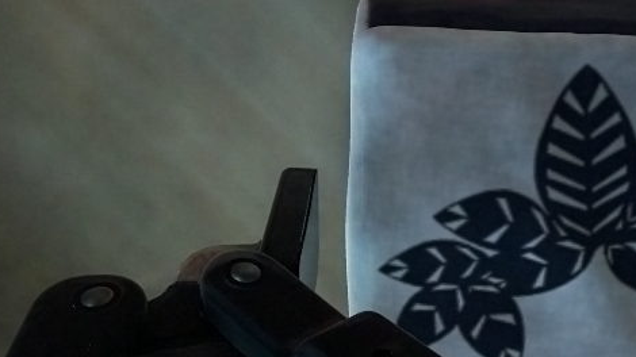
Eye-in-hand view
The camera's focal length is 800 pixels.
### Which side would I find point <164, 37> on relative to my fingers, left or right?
left

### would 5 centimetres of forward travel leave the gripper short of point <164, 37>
yes

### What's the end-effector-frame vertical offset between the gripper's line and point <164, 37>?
up by 1.7 centimetres

